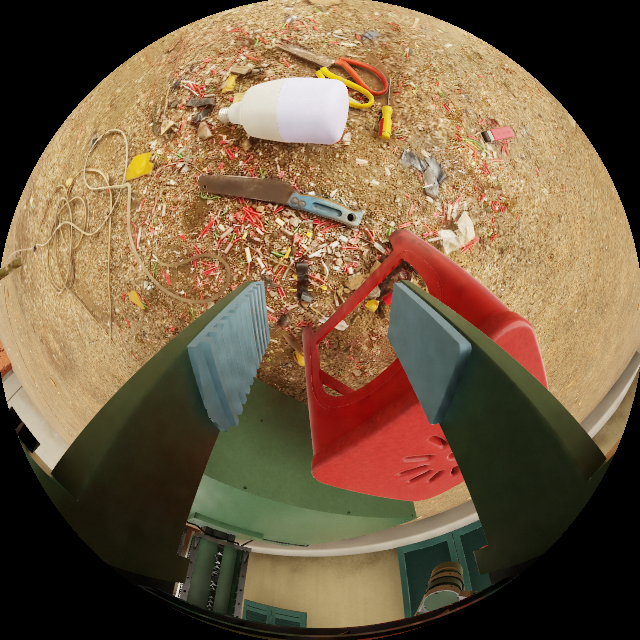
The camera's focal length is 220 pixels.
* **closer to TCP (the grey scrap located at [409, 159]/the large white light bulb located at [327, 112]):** the large white light bulb
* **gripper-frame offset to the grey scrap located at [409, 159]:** right by 12.9 centimetres / up by 14.5 centimetres / forward by 25.5 centimetres
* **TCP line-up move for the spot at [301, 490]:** left by 2.7 centimetres / down by 26.8 centimetres
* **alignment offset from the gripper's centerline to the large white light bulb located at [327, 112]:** right by 0.4 centimetres / up by 16.3 centimetres
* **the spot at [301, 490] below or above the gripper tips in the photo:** below
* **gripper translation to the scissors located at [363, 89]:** right by 6.0 centimetres / up by 25.9 centimetres / forward by 24.4 centimetres
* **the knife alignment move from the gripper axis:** left by 6.3 centimetres / up by 8.0 centimetres
